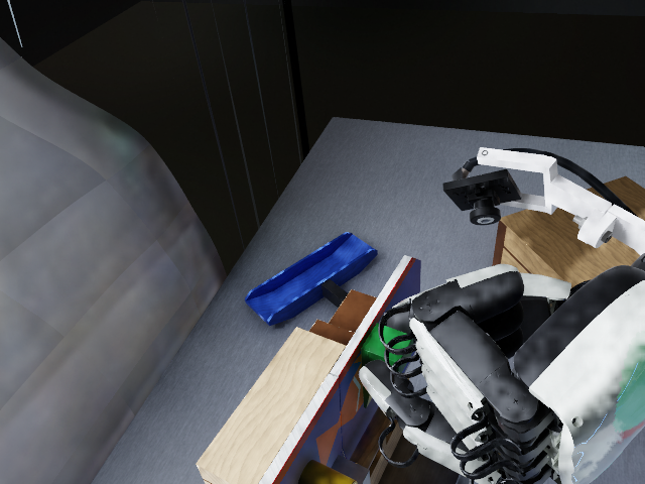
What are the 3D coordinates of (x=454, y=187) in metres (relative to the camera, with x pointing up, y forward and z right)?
(0.031, 0.315, 0.074)

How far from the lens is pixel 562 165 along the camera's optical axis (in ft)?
1.00

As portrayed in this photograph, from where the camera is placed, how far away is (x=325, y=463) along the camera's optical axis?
32.2 centimetres

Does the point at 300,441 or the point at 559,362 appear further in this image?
the point at 300,441

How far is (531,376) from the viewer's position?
21.3 cm

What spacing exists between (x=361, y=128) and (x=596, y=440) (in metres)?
0.69

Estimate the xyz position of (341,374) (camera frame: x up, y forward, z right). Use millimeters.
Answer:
(-73, 308, 10)

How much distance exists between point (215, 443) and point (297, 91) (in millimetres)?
1206

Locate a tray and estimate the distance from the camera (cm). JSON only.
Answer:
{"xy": [337, 266], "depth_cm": 62.0}

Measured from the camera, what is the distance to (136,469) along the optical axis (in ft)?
1.53

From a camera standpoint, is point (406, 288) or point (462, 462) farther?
point (406, 288)

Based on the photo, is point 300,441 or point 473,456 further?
point 300,441

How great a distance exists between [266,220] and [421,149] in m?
0.25

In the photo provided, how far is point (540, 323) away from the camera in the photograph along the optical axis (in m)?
0.30

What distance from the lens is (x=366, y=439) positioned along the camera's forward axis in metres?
0.35

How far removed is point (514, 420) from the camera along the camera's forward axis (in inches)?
8.29

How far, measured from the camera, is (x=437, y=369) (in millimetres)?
237

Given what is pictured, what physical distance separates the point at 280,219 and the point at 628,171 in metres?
0.44
